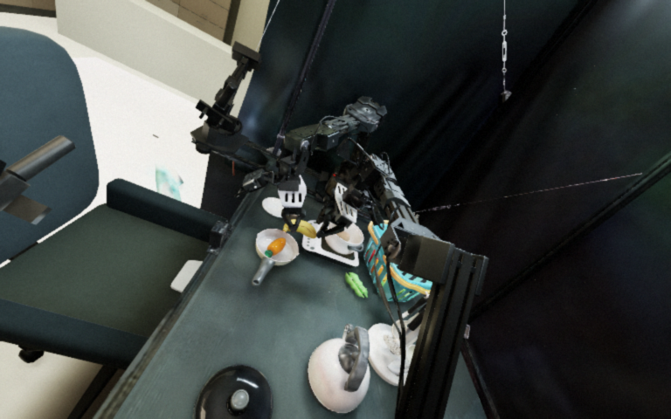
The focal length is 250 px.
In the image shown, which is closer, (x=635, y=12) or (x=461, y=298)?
(x=461, y=298)

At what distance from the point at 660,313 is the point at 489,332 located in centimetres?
33.4

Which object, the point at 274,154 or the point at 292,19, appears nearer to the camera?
the point at 292,19

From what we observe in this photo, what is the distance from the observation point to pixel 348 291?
0.711 meters

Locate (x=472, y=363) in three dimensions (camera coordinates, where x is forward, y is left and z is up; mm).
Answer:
(687, -370, -418)

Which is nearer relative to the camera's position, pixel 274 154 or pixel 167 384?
pixel 167 384

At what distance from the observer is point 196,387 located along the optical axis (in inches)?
15.76

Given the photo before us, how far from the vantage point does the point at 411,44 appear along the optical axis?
36.42 inches

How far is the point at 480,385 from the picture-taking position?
64.2 centimetres

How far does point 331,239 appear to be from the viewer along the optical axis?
0.749m

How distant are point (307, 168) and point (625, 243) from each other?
39.58 inches

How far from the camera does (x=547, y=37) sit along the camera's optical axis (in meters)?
0.894

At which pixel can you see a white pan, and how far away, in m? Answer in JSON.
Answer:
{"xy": [286, 255], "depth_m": 0.703}

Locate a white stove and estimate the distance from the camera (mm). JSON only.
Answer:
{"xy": [348, 261], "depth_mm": 756}

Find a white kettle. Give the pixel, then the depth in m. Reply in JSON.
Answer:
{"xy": [350, 394], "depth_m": 0.445}

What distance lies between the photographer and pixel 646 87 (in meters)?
0.598

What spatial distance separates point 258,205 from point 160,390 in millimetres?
526

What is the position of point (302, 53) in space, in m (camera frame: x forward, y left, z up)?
(0.948, 0.122, 0.583)

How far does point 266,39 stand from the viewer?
991 mm

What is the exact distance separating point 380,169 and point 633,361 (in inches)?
22.03
